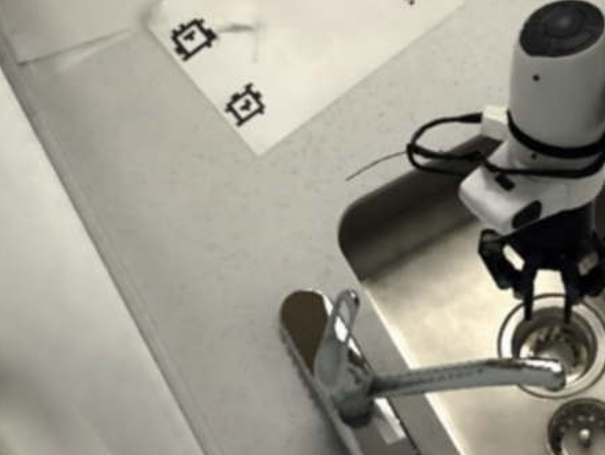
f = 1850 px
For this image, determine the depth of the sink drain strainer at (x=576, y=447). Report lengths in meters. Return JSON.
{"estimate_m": 1.90}
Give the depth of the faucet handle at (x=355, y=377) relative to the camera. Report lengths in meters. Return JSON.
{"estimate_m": 1.71}
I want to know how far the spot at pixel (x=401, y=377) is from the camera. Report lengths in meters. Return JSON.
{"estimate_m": 1.72}
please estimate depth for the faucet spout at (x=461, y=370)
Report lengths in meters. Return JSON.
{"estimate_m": 1.67}
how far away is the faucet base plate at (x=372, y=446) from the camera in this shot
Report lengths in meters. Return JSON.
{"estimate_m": 1.76}
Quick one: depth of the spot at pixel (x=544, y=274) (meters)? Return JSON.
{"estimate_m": 1.99}
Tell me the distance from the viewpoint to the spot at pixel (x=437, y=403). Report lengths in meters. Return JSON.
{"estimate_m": 1.94}
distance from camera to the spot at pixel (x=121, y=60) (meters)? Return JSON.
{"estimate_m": 1.99}
